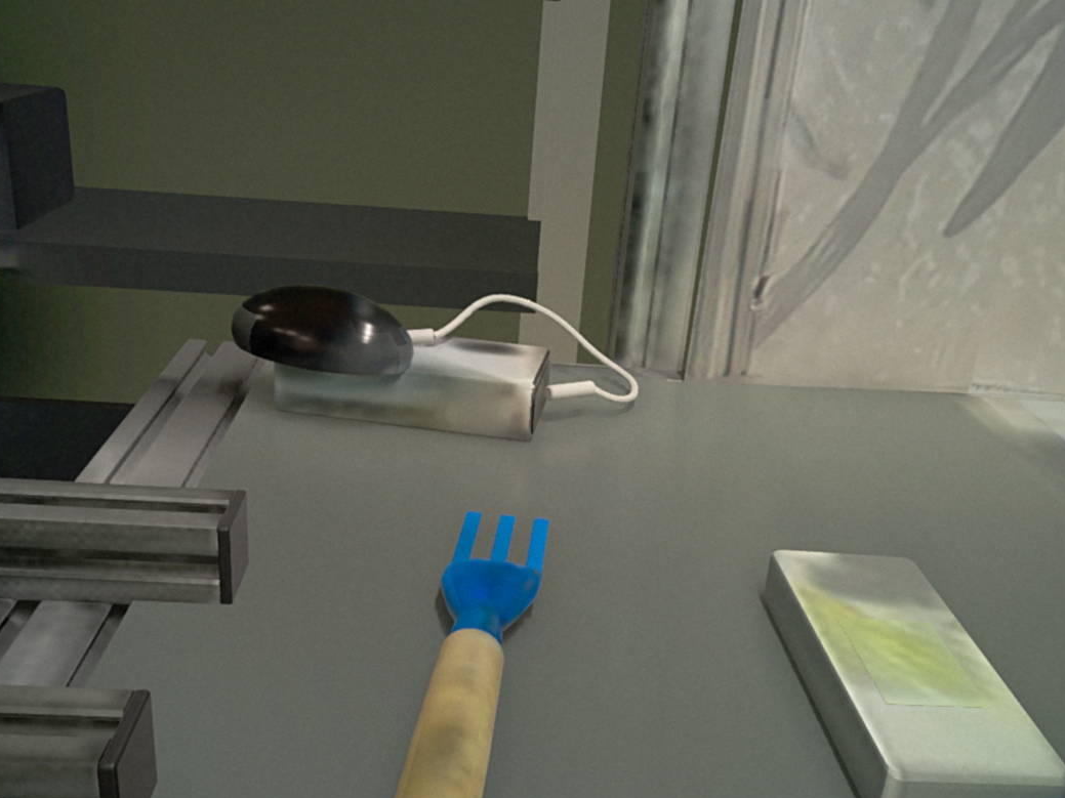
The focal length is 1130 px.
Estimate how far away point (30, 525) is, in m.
0.349
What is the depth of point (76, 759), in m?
0.247
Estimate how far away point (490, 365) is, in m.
0.518
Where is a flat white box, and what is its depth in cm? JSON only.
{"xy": [878, 628], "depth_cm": 34.3}
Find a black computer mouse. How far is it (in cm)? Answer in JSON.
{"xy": [298, 313], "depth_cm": 49.1}
